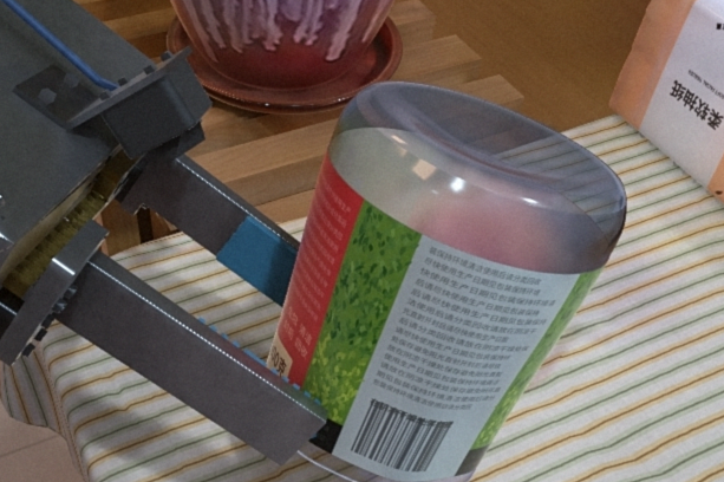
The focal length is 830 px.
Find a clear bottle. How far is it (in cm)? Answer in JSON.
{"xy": [504, 216], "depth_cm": 20.2}
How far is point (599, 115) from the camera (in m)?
1.013
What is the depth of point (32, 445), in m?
1.193
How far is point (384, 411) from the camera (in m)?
0.238
